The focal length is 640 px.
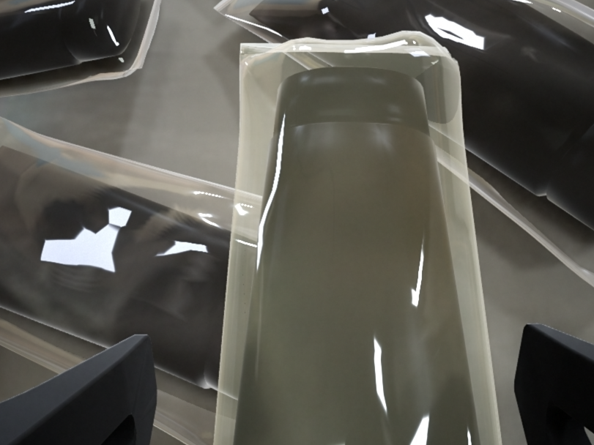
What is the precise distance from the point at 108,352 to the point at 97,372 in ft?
0.037

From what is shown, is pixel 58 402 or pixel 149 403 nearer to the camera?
pixel 58 402

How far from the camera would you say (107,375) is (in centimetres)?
8.9

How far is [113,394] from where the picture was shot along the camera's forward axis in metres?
0.091

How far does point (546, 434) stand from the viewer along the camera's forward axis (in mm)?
98

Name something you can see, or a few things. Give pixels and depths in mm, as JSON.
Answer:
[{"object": "bagged tube", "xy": [368, 229], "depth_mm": 125}]

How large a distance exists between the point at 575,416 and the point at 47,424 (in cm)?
6.9

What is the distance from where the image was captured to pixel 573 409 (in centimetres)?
8.9

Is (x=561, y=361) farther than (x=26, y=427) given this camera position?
Yes

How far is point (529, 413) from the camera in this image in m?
0.106

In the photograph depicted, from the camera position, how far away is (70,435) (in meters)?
0.077

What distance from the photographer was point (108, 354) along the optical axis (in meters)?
0.097

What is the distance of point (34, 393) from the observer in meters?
0.079

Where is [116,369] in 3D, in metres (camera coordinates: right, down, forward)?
(-0.026, 0.021, 0.092)

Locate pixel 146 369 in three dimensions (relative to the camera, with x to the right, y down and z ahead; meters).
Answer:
(-0.026, 0.025, 0.109)

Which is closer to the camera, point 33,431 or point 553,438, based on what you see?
point 33,431
